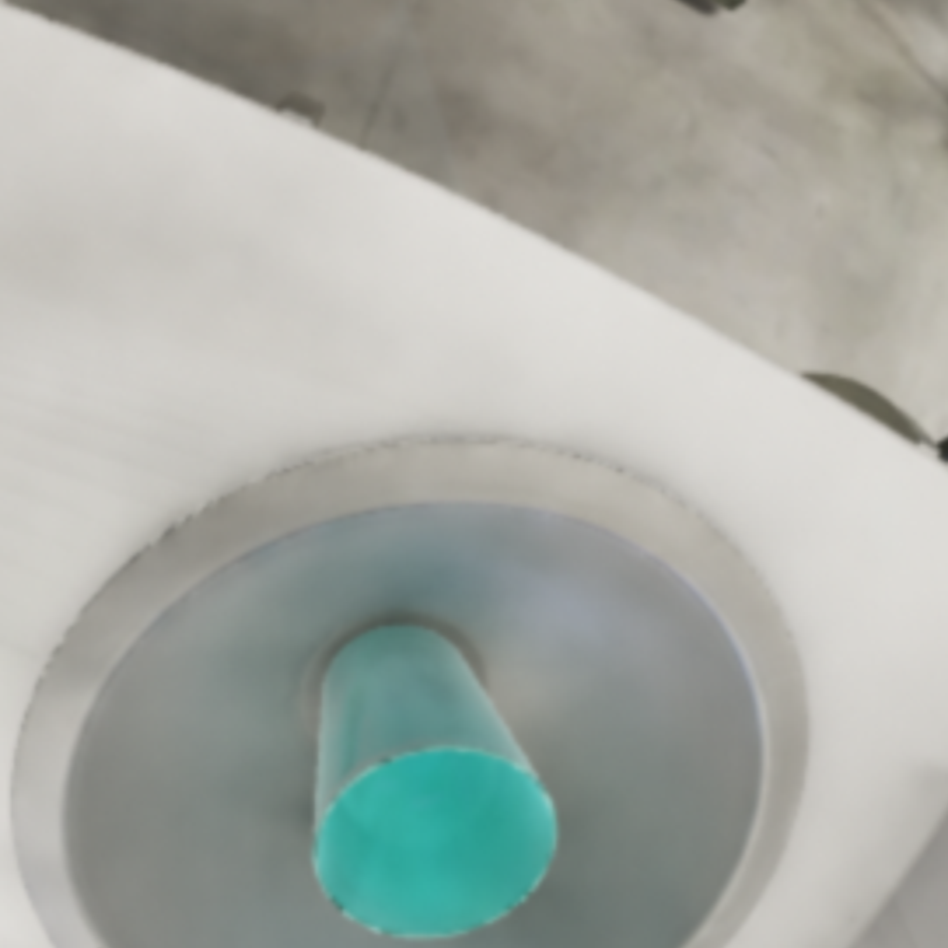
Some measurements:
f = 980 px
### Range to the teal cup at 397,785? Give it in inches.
About 9.1 in

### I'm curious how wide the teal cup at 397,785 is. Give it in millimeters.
About 43 mm

